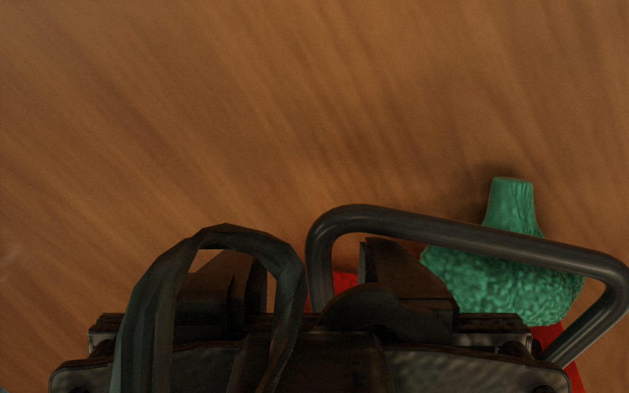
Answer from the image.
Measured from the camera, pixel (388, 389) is 92 mm away.
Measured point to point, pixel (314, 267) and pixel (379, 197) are 50 mm apart.
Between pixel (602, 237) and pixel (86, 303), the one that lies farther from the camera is pixel (86, 303).
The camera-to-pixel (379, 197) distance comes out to 208 mm.
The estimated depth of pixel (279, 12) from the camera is 170 mm.
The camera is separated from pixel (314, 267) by 171 mm.
